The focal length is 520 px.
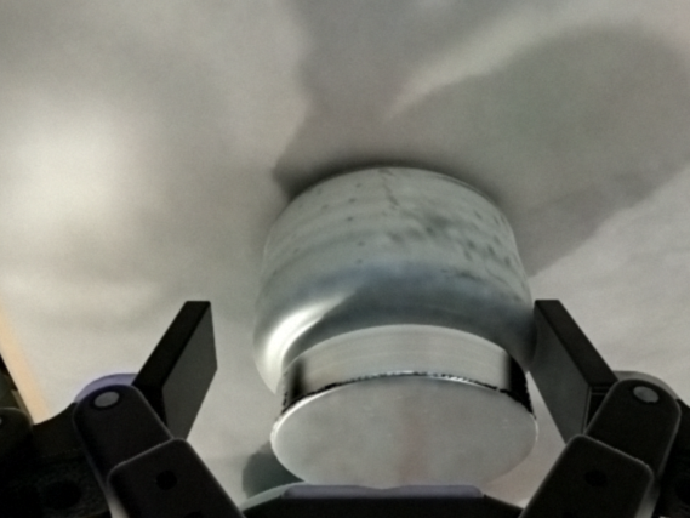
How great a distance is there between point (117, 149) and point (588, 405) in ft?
0.435

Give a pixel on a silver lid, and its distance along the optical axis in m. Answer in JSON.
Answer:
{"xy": [475, 430], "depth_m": 0.122}

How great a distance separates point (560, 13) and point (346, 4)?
4.9cm

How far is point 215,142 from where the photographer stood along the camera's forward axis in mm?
141

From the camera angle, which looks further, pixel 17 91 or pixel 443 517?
pixel 17 91

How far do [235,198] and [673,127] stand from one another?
0.407 ft

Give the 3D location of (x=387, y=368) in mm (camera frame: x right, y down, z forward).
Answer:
(9, 22, 109)

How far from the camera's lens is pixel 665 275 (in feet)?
0.576

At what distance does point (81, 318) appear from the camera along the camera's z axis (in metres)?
0.199

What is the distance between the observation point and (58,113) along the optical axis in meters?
0.136

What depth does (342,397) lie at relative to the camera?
0.370ft

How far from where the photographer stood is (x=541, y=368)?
0.447ft

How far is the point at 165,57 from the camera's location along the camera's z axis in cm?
12.4

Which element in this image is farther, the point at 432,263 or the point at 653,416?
the point at 432,263

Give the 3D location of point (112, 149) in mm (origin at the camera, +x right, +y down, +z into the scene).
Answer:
(-64, -31, 144)

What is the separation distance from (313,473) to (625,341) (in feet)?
0.444

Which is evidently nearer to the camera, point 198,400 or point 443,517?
point 443,517

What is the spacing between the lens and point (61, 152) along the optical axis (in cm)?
14.5
